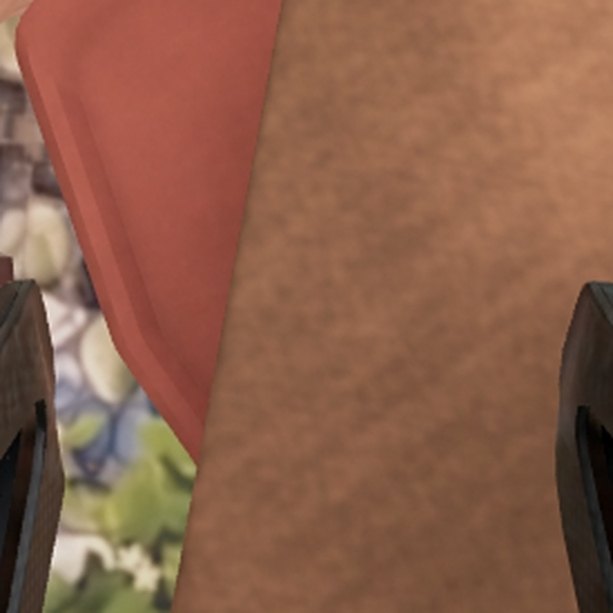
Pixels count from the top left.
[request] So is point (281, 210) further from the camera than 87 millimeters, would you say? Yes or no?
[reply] Yes
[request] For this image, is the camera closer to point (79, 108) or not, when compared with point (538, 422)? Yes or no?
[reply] No
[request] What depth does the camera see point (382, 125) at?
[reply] Approximately 210 millimeters
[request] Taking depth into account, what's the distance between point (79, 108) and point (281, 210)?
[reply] Approximately 137 millimeters
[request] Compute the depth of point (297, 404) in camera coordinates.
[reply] Approximately 213 millimeters
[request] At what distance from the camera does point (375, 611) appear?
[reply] Approximately 217 millimeters
